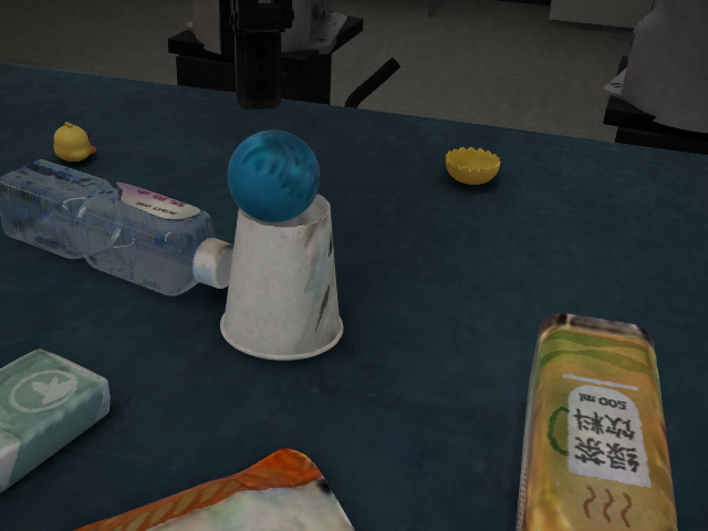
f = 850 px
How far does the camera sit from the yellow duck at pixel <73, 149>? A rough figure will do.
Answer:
71cm.
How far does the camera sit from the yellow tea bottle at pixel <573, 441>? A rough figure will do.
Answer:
36cm.
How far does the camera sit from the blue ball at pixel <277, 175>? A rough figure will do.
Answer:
45cm.
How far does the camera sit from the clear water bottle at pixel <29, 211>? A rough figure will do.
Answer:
58cm.
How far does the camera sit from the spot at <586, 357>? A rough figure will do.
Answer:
41cm.
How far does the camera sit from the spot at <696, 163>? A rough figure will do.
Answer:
78cm.
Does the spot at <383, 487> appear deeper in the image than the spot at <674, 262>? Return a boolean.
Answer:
False
